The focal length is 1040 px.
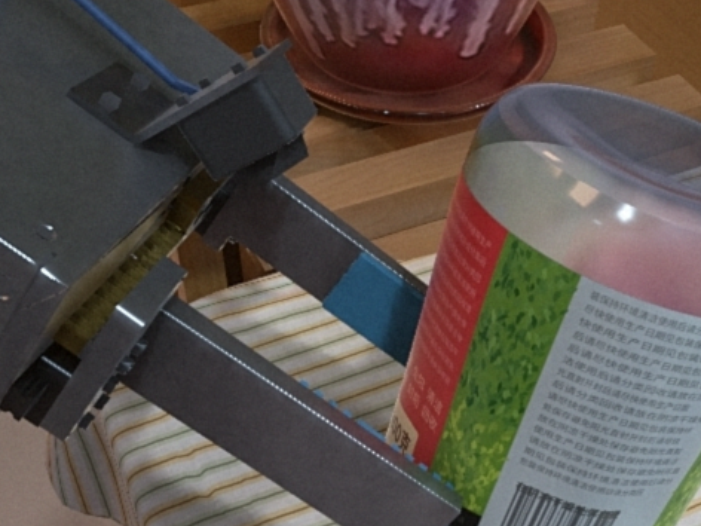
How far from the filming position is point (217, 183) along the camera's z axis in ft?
0.87

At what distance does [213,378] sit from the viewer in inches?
9.02

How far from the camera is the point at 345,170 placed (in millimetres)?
503

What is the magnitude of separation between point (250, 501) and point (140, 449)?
0.145ft

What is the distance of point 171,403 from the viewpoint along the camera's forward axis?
0.23m

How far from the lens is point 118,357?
209 mm

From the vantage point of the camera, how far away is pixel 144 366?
0.23 m

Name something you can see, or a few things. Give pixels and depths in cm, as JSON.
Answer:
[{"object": "clear bottle", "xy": [685, 253], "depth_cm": 19.9}]

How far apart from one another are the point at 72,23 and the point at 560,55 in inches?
14.01

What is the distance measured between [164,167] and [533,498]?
0.11 meters

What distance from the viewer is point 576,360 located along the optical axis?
0.21 m

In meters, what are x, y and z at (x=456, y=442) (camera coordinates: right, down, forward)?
(0.025, 0.041, 0.237)

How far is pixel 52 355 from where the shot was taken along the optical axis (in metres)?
0.21

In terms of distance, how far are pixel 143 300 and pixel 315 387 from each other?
0.17 metres

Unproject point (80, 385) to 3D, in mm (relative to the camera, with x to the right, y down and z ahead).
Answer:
(-54, 25, 214)
